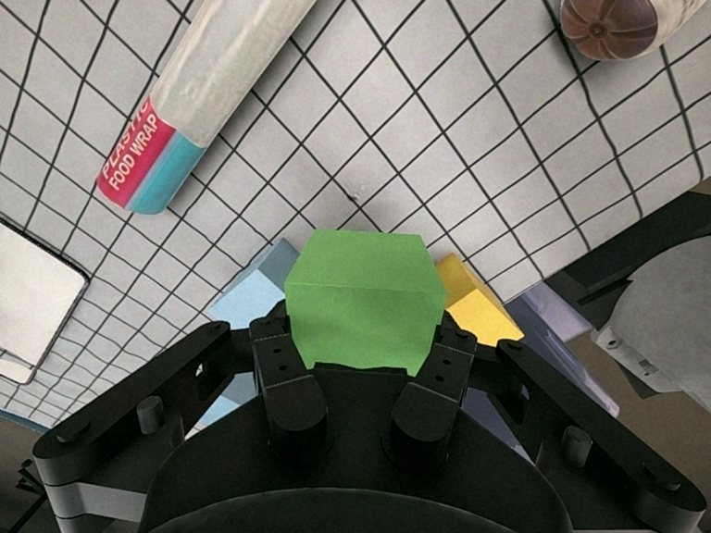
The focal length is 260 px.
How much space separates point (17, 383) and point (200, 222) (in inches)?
18.21

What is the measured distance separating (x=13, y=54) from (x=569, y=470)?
1.369 feet

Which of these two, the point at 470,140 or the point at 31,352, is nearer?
the point at 470,140

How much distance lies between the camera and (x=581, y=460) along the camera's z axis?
0.06m

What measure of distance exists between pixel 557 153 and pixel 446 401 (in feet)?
0.83

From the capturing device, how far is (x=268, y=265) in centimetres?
22.0

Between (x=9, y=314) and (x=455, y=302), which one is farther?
(x=9, y=314)

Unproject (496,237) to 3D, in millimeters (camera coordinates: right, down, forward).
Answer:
(140, -29, 255)

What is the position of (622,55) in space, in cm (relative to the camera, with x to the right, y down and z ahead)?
(16.4, -13.0, 15.7)

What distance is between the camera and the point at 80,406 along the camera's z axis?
43.9cm

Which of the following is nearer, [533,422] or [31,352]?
[533,422]

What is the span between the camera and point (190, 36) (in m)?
0.16

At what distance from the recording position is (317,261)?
0.13m

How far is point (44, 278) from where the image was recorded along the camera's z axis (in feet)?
1.00

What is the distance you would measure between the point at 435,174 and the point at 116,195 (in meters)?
0.27

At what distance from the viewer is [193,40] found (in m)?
0.16

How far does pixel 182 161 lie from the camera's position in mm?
204
